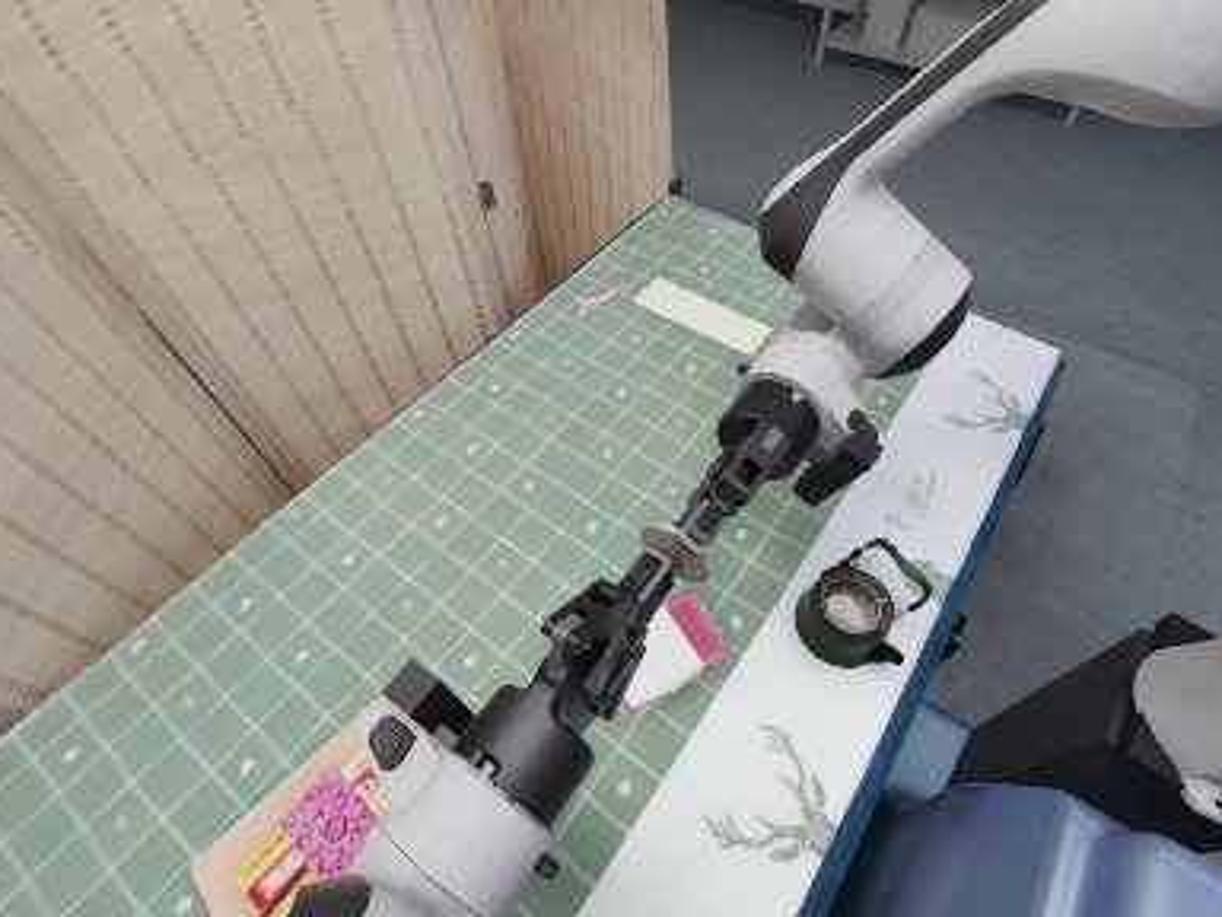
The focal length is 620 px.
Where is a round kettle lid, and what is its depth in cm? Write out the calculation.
Pixel: (685, 571)
Edges: (649, 525), (706, 582)
Span in pixels = sqrt((706 - 649)^2 + (582 - 525)^2) = 81 px
Real span: about 5.9 cm
Distance = focal length * real span / span in pixels = 620 * 5.9 / 81 = 45.2 cm
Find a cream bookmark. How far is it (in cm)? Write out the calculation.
Pixel: (717, 316)
Edges: (636, 285), (760, 341)
Span in pixels = sqrt((760 - 636)^2 + (341 - 285)^2) = 136 px
Real span: about 22.1 cm
Distance = focal length * real span / span in pixels = 620 * 22.1 / 136 = 100.8 cm
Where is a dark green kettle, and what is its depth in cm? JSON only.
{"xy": [851, 584], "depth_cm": 63.2}
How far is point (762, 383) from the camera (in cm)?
51.3
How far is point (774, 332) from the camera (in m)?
0.933
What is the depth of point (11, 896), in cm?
53.7
